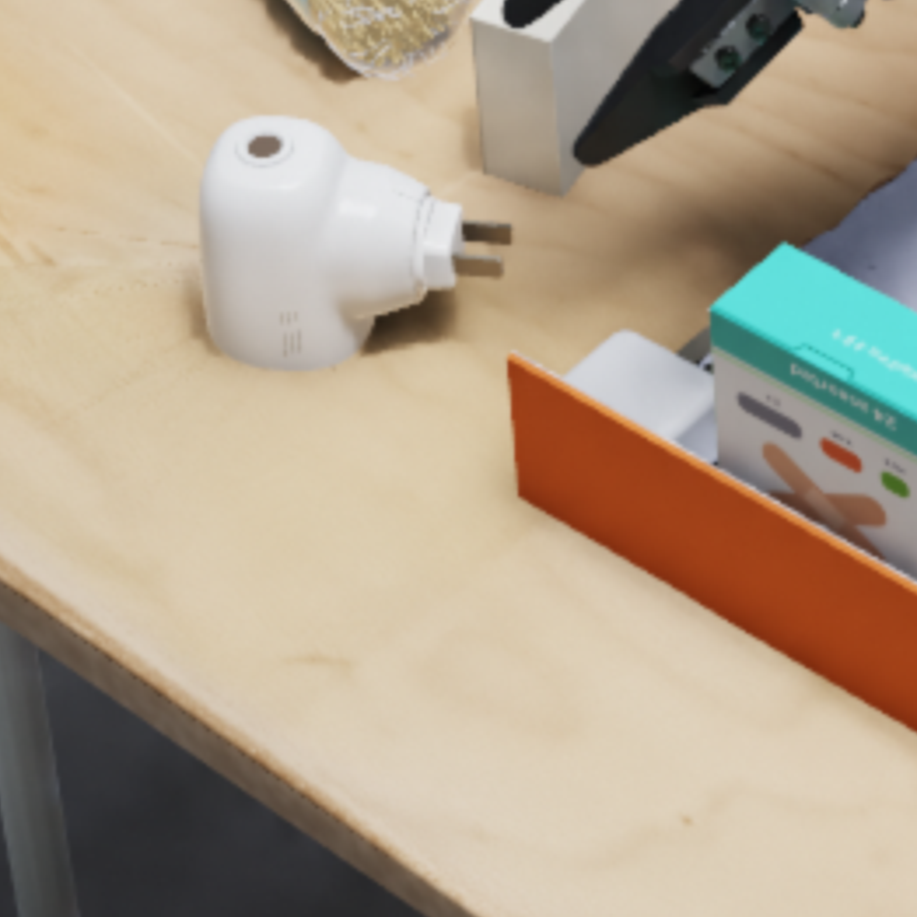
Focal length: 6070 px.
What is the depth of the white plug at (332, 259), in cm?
157.7
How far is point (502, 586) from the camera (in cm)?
145.3
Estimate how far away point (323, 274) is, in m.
1.494
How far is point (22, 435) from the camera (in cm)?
150.0
